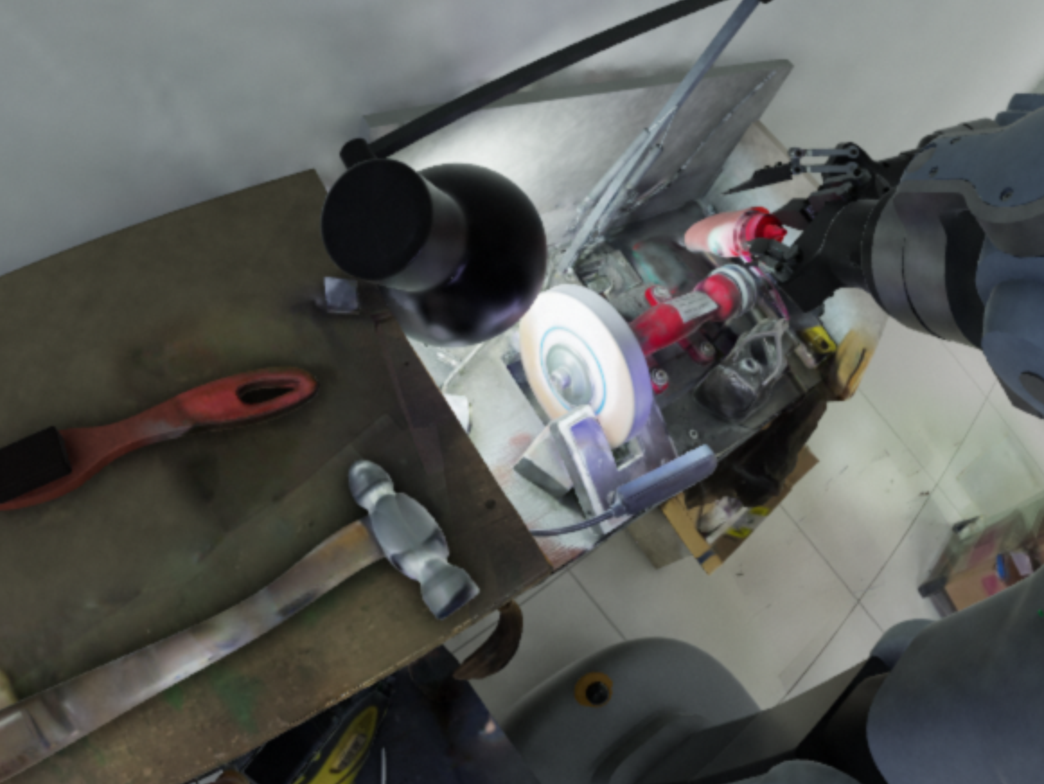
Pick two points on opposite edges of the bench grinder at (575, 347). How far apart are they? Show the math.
Real size ≈ 13.8 cm
Edges: (546, 289), (623, 443)
Size in the image = √((623 − 546)² + (443 − 289)²) = 172 px
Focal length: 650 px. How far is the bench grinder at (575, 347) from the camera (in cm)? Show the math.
Distance = focal length × real size ÷ size in the image = 650 × 13.8 ÷ 172 = 52.2 cm
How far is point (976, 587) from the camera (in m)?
1.46
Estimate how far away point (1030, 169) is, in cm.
15.4
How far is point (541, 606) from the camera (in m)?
1.30
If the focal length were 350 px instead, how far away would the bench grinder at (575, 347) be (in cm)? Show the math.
Distance = focal length × real size ÷ size in the image = 350 × 13.8 ÷ 172 = 28.1 cm
